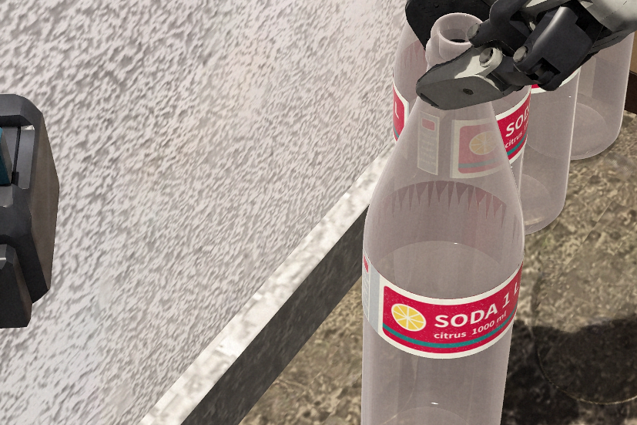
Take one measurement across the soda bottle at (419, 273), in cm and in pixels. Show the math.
Physical size ≈ 8.2 cm
Opposite edges: (362, 273), (521, 274)
Apparent size = sqrt((521 - 362)^2 + (274 - 273)^2) = 159 px
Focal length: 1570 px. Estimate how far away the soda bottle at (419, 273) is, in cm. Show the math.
Distance = focal length * physical size / apparent size = 1570 * 8.2 / 159 = 81.0 cm
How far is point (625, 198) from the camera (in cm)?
113.1
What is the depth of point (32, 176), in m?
0.30
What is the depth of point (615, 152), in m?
1.17
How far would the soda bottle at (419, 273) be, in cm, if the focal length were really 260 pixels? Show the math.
Distance = focal length * physical size / apparent size = 260 * 8.2 / 159 = 13.4 cm
